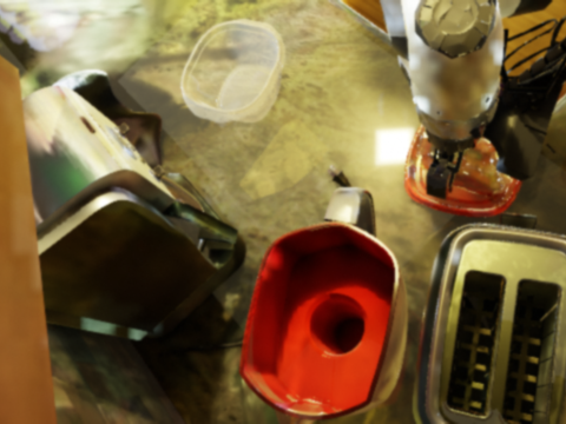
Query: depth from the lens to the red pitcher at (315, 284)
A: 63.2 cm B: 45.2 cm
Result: A: 63.2 cm
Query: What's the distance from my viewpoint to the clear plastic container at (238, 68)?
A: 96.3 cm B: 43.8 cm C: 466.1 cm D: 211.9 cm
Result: A: 96.3 cm
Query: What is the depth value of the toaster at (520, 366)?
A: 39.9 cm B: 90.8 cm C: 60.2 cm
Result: C: 60.2 cm
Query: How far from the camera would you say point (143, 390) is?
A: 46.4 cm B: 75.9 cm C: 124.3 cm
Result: B: 75.9 cm
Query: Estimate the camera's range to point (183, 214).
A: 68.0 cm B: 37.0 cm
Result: A: 68.0 cm
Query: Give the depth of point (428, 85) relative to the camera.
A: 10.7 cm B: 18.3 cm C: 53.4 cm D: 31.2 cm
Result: C: 53.4 cm
